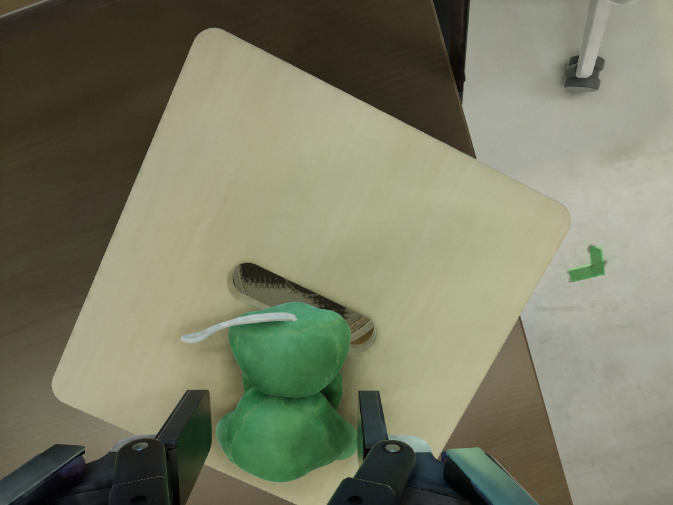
Input: Where along the depth axis is the office chair at (581, 79), counting from the camera in inches? Number only.
Output: 35.7
Input: What's the camera's distance to the green plush toy at (277, 415) in inches? Number only.
Output: 6.6
Input: Work out whether the spot at pixel (397, 490) or the spot at pixel (536, 378) is the more distant one.
Output: spot at pixel (536, 378)
Input: Depth check: which is nearer the camera, the spot at pixel (219, 475) or the spot at pixel (477, 28)?
Output: spot at pixel (219, 475)
Input: Tell which is farther away: the spot at pixel (310, 196) or the spot at pixel (551, 187).
Output: spot at pixel (551, 187)
Input: What's the distance from my viewpoint to the spot at pixel (505, 479) in inches? Number only.
Output: 4.7
